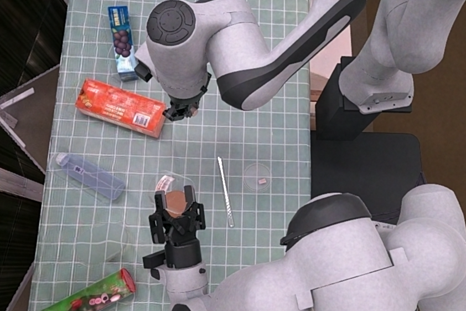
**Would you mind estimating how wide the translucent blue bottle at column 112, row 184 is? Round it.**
Approx. 5 cm

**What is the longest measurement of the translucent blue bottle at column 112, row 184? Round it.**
Approx. 17 cm

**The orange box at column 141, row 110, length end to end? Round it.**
Approx. 23 cm

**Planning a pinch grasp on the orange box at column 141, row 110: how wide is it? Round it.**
Approx. 10 cm

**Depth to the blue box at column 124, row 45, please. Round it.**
Approx. 109 cm

